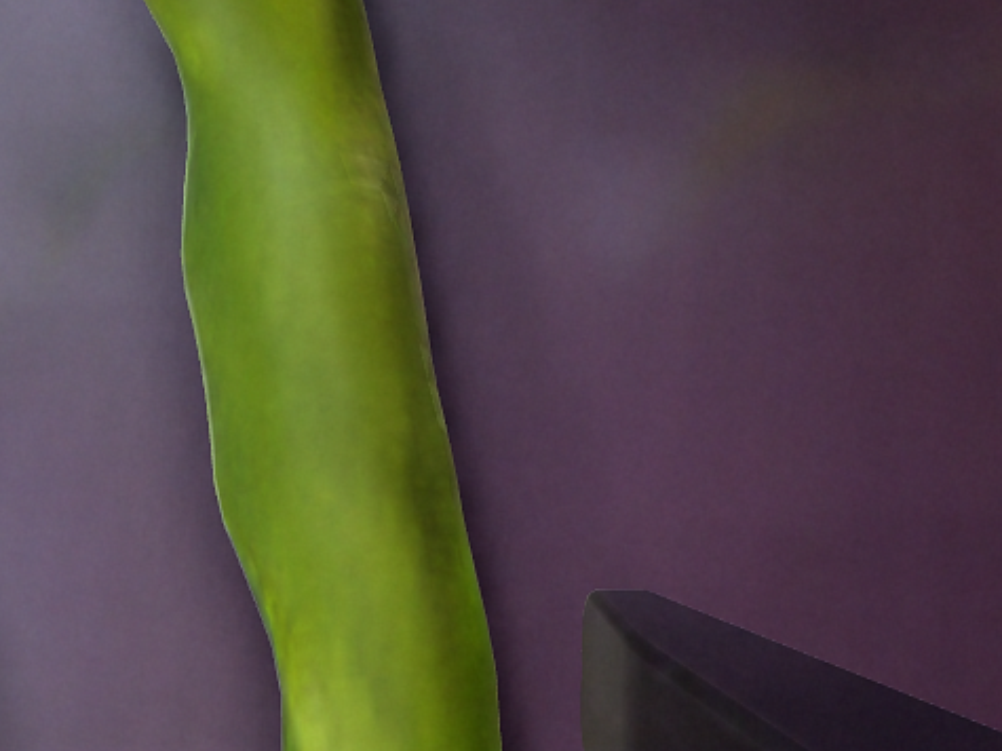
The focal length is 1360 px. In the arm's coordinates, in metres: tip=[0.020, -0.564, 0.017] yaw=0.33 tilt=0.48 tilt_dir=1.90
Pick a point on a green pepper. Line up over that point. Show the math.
Green pepper: at (283, 410)
Where the gripper would land: (299, 691)
Error right in the image ~ -0.002 m
Error up in the image ~ 0.029 m
Image right, in the arm's axes = (cos(yaw), sin(yaw)) = (cos(0.33), sin(0.33)) = (0.946, 0.324)
Image up, in the arm's axes = (-sin(yaw), cos(yaw)) = (-0.324, 0.946)
Move = error right * image right + error up * image up = -0.002 * (0.946, 0.324) + 0.029 * (-0.324, 0.946) = (-0.011, 0.027) m
Target = tip + move = (0.020, -0.564) + (-0.011, 0.027) = (0.009, -0.537) m
Distance to move = sqrt((-0.011)**2 + 0.027**2) = 0.029 m
Lined up already (within 0.02 m)? 0.029 >= 0.02, so no
